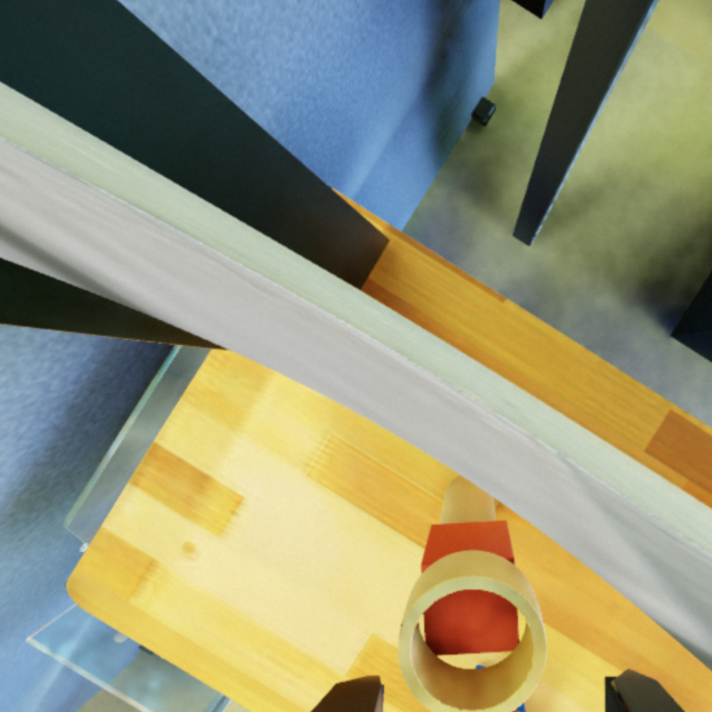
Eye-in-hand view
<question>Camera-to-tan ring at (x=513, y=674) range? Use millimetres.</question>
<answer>Approximately 106 mm.</answer>
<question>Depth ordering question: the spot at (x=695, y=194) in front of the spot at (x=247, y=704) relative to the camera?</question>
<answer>no</answer>
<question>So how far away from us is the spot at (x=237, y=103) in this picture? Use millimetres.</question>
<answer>Estimated at 284 mm.</answer>
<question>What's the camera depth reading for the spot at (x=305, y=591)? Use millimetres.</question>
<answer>About 263 mm from the camera.</answer>
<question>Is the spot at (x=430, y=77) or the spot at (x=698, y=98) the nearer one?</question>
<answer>That would be the spot at (x=430, y=77).</answer>
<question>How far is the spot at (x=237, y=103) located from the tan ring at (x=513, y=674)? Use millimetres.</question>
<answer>That's roughly 320 mm.</answer>
